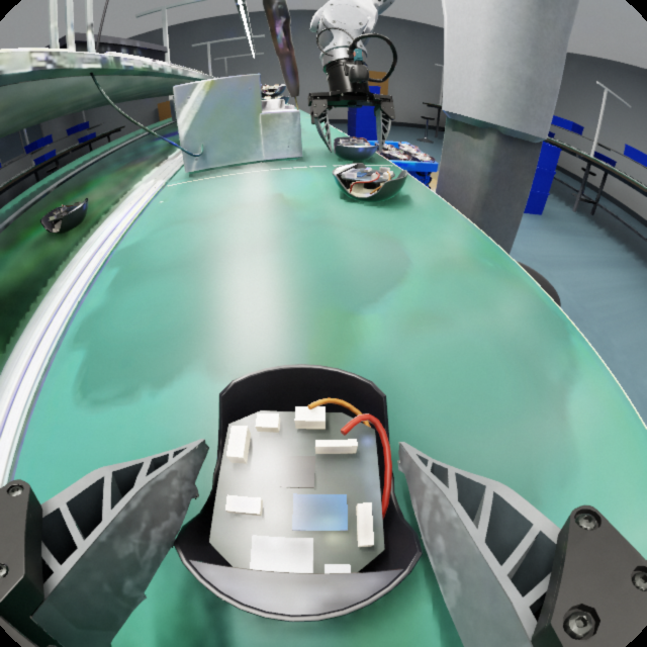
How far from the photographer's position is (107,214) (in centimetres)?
33.5

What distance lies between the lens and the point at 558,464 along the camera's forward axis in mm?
102

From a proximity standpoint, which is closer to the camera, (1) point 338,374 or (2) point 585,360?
(1) point 338,374

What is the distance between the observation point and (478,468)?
4.20 inches

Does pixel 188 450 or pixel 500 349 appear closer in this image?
pixel 188 450

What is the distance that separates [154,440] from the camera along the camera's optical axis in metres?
0.116

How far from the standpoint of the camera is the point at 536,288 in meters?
0.199

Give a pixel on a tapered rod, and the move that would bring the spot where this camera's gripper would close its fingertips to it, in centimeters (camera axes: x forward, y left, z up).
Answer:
[286,57], offset (28.1, 5.5, 50.2)

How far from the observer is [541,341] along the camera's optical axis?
15.9cm

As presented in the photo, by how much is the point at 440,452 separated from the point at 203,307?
154mm

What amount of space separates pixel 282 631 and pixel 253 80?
534mm

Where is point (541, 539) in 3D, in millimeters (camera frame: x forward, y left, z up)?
(38, -42, -42)

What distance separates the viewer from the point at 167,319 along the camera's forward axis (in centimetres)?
17.2

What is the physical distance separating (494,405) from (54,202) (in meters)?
0.830

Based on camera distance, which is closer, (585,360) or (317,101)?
(585,360)

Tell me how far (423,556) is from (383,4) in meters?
0.907

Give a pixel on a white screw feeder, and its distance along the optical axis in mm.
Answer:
[229, 111], 358 mm

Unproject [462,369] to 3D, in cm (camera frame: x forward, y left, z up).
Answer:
(14.5, -7.2, -2.4)

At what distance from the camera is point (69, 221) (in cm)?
29.8
